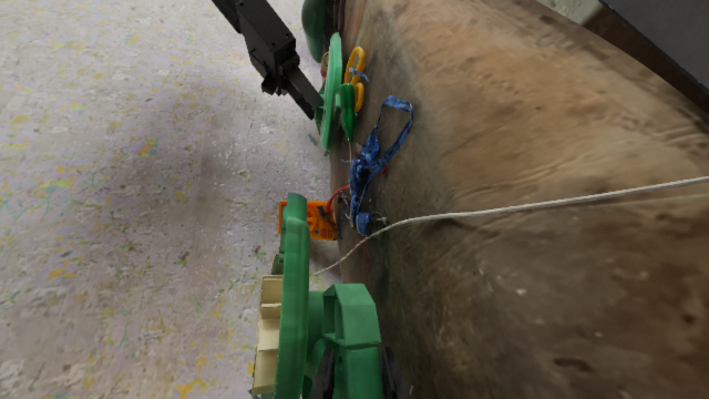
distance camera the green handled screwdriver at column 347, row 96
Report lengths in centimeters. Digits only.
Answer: 33.0
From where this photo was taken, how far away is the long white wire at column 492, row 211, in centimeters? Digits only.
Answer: 13.1
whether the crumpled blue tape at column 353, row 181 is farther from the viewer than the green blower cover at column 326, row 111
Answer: no
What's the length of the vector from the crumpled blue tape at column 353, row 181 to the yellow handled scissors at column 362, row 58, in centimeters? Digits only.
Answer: 16.2
